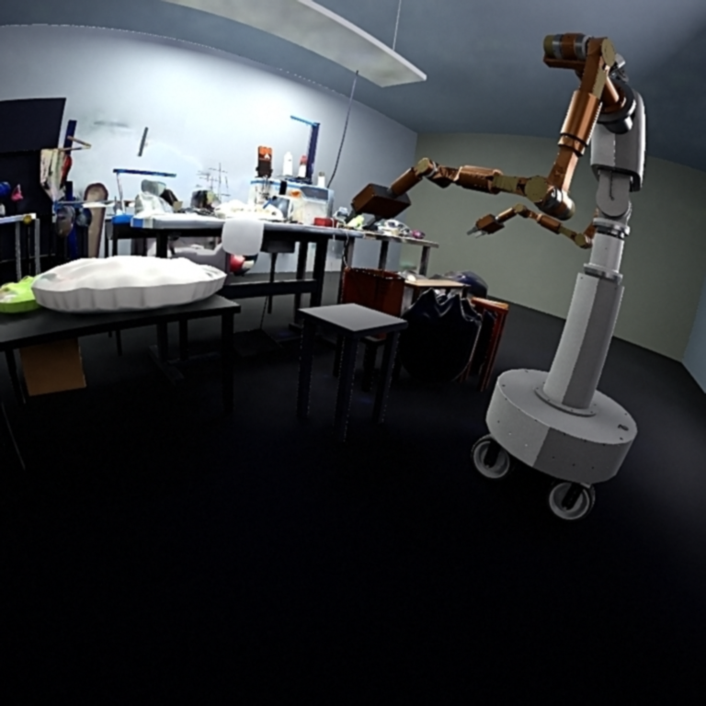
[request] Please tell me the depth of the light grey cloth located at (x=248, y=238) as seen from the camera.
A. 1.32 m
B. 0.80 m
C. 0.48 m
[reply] A. 1.32 m
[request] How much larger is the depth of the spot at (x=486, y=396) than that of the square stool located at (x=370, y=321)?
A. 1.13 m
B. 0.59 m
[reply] B. 0.59 m
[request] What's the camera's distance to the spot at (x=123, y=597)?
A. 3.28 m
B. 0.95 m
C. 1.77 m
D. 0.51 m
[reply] D. 0.51 m
